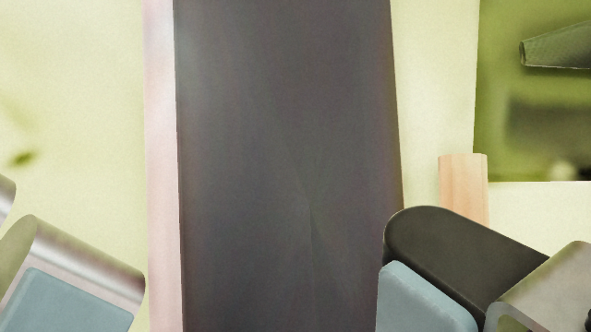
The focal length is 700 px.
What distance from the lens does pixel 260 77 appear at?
0.488 ft

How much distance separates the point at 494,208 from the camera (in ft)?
0.61

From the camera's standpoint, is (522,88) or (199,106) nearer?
(199,106)

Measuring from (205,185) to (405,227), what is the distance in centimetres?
4.1

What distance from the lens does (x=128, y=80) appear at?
18.8 cm

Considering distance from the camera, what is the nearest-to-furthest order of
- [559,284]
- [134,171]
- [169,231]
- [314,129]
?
[559,284] → [169,231] → [314,129] → [134,171]

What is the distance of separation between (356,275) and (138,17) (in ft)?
0.30

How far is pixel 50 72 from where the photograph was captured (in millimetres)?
187

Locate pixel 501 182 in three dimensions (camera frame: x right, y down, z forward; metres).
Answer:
(0.056, 0.004, 0.188)

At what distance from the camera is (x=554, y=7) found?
197 mm

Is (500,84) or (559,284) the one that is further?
(500,84)

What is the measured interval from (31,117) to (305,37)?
0.259ft

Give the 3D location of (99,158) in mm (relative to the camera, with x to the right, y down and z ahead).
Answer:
(-52, -2, 185)

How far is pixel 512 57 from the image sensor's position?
0.20 meters

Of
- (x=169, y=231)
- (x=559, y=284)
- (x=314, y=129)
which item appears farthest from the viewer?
(x=314, y=129)

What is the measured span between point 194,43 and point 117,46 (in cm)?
5.9

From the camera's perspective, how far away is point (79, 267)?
0.12 meters

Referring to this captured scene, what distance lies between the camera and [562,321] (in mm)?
92

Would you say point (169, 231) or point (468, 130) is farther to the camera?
point (468, 130)

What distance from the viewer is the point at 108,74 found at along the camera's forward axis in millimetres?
188

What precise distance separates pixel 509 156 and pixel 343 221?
59 mm

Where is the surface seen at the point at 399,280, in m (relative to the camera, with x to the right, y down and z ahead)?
(0.016, 0.018, 0.109)

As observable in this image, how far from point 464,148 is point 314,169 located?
52 mm
